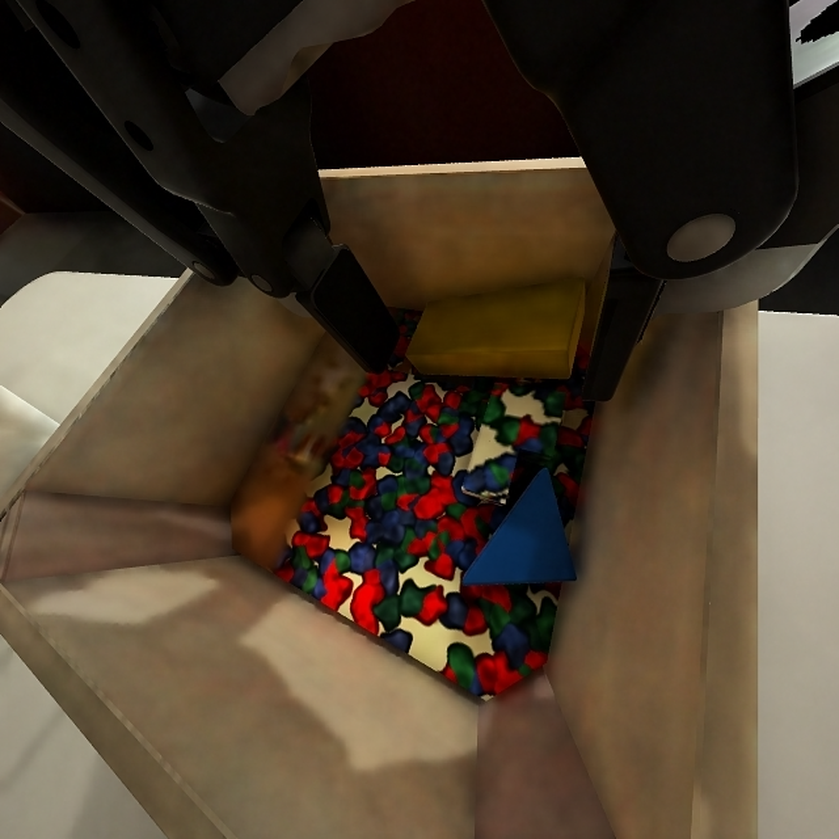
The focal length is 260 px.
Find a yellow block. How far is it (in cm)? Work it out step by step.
Pixel: (504, 342)
Edge pixels: (416, 327), (580, 327)
Apparent span = 580 - 416 = 164 px
True span ≈ 5.9 cm
Depth = focal length · true span / apparent span = 260 · 5.9 / 164 = 9.4 cm
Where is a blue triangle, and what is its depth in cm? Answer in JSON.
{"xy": [506, 561], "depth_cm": 7.0}
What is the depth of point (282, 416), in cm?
11.7
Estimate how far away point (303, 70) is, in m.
0.035
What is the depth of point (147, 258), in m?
0.791
